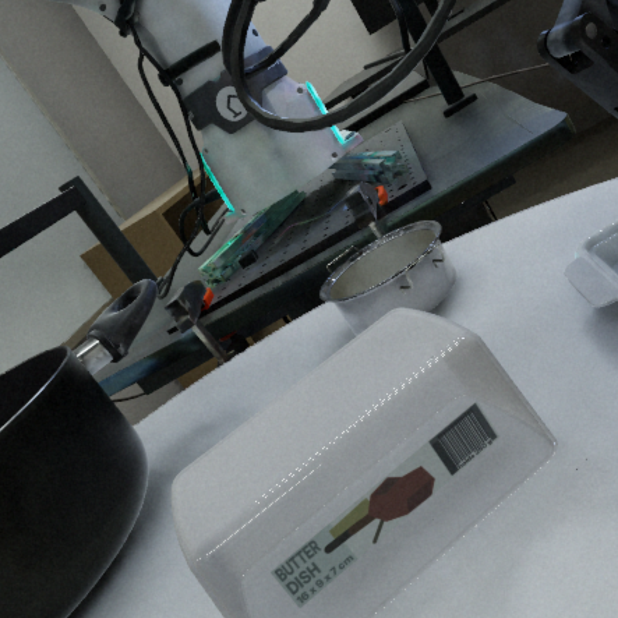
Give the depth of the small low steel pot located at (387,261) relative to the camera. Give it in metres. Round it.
~0.54 metres
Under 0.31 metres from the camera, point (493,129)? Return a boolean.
False
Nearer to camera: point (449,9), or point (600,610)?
Point (600,610)
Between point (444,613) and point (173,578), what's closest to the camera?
Point (444,613)
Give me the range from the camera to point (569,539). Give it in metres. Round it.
~0.23 metres
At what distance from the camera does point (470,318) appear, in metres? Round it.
~0.42 metres
